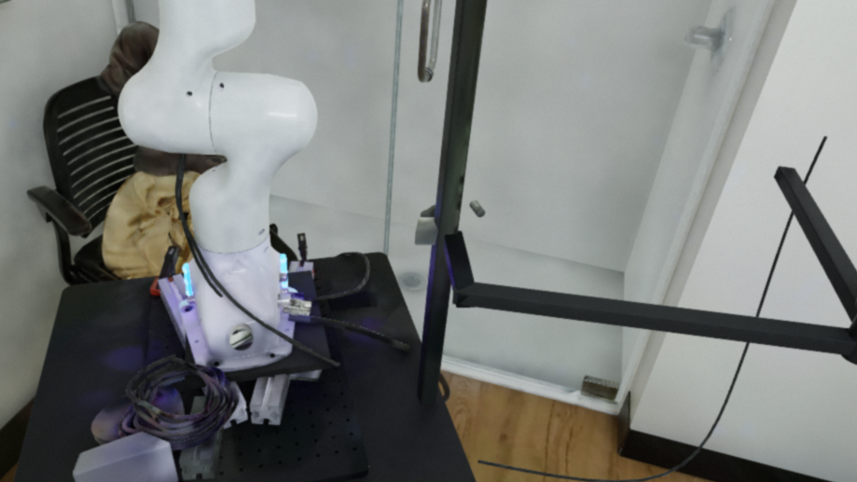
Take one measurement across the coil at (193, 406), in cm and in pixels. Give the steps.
True size: about 13.8 cm
Edges: (125, 390), (231, 416)
Size in pixels = sqrt((231 - 125)^2 + (416 - 390)^2) = 109 px
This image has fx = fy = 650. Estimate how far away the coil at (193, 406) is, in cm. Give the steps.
Distance from the camera = focal length * true size / size in pixels = 650 * 13.8 / 109 = 82.3 cm
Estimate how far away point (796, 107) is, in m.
1.24
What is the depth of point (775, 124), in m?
1.27
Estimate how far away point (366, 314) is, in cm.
115.2
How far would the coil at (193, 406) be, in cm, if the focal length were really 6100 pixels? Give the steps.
Distance from the camera = focal length * true size / size in pixels = 6100 * 13.8 / 109 = 772.3 cm
